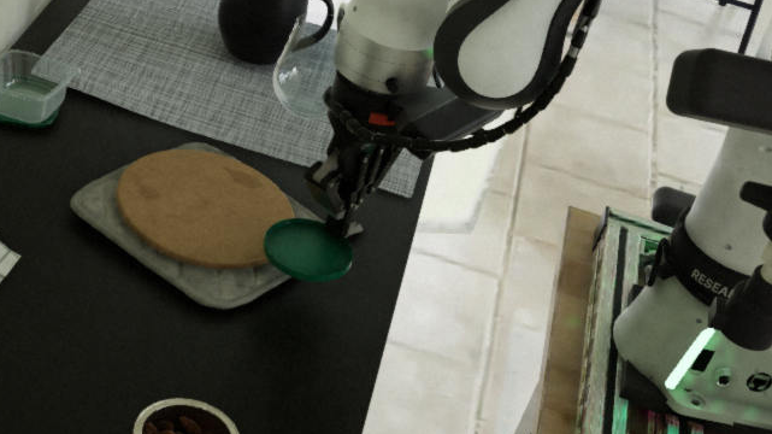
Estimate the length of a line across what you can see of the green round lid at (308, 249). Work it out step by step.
True span ≈ 8.7 cm
Endpoints: (265, 235), (350, 264)
Span in pixels = √((350 - 265)² + (264 - 235)²) = 90 px
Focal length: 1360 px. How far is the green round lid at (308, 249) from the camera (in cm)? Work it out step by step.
Distance from the camera = focal length × true span / span in pixels = 1360 × 8.7 / 90 = 131.5 cm
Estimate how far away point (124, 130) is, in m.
1.48
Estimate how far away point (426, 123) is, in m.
1.16
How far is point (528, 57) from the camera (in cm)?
105.3
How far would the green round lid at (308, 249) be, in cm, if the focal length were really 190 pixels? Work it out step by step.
Distance from the camera = focal length × true span / span in pixels = 190 × 8.7 / 90 = 18.4 cm
